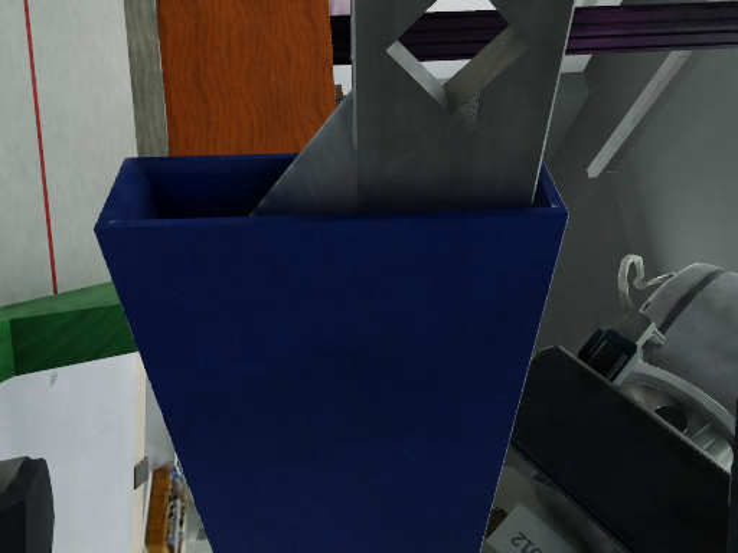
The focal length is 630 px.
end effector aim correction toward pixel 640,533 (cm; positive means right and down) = 6.2, 3.3
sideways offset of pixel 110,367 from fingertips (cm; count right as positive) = -19.4
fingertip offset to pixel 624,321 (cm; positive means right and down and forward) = 7.2, -1.1, 9.9
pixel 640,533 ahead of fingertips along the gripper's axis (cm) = 6.2
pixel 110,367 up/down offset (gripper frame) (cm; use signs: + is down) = 6.5
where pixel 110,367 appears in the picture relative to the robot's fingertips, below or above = above
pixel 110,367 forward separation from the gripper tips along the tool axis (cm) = 39.0
